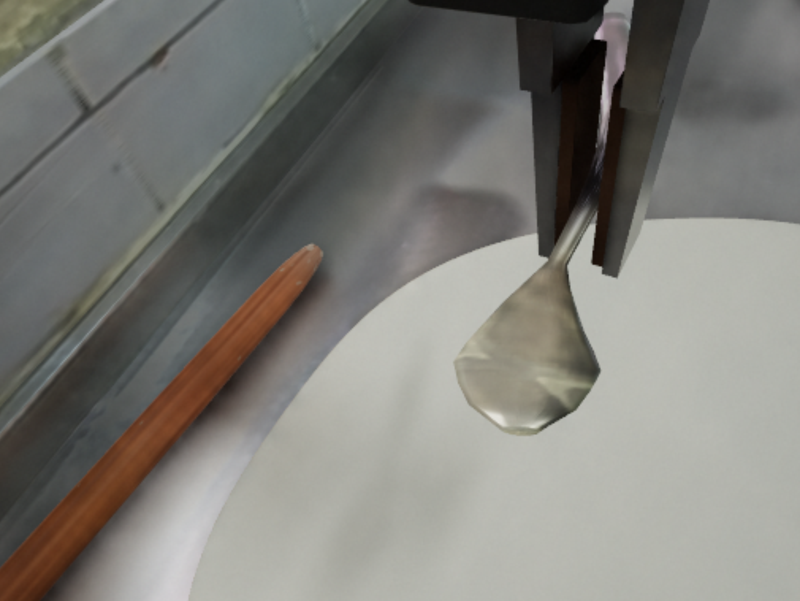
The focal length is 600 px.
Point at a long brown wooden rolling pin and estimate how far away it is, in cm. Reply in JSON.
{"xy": [167, 419], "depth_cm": 32.0}
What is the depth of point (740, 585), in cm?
24.4
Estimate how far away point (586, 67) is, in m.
0.11
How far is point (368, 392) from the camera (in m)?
0.33
